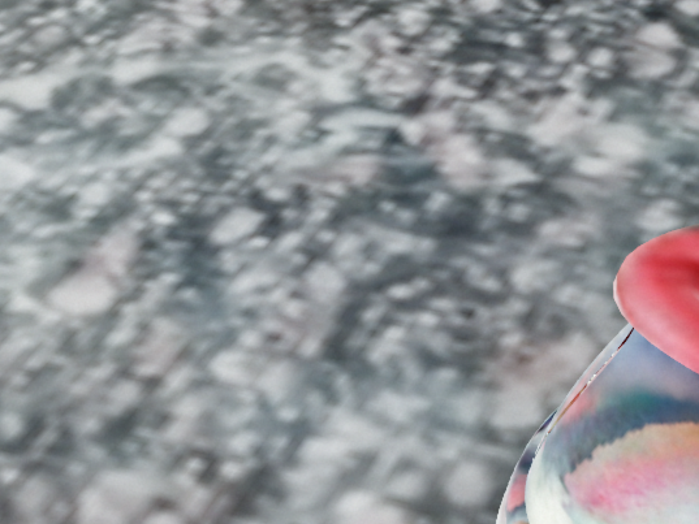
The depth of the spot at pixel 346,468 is 0.33 m.
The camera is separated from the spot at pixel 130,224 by 0.42 m.
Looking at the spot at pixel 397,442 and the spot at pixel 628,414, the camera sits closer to the spot at pixel 628,414.
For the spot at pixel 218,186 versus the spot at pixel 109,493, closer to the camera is the spot at pixel 109,493.
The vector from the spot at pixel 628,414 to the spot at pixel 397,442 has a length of 0.10 m.
